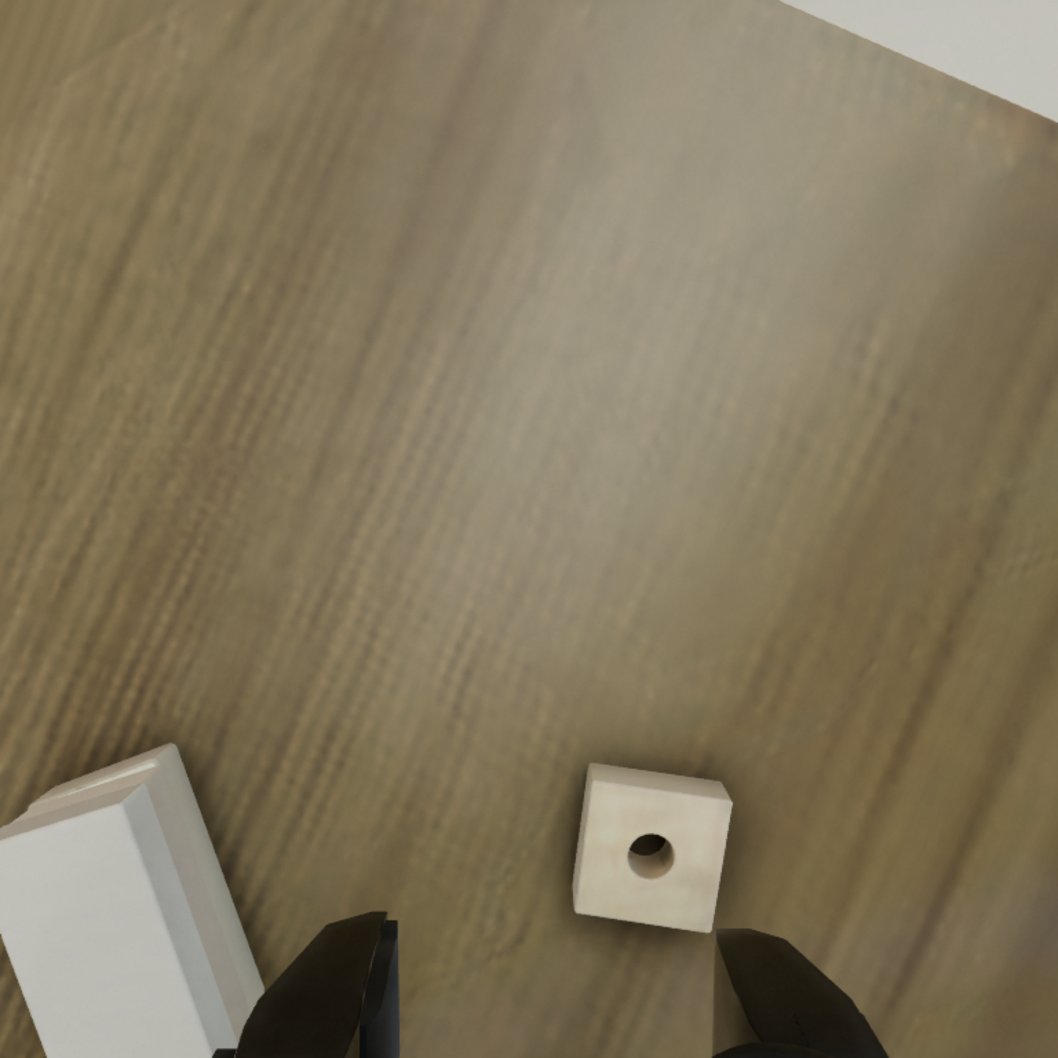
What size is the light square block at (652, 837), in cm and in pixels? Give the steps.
True size ≈ 3.2 cm
Edge pixels: (640, 922), (662, 772)
Apparent size = sqrt((662 - 640)^2 + (922 - 772)^2) = 152 px
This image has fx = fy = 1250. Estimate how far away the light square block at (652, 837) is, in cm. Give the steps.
Distance from the camera = focal length * true size / apparent size = 1250 * 3.2 / 152 = 26.3 cm
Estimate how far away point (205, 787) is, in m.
0.278
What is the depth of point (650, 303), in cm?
26.9
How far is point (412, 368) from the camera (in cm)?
27.1
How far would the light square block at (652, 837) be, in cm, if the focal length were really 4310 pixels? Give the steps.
Distance from the camera = focal length * true size / apparent size = 4310 * 3.2 / 152 = 90.7 cm
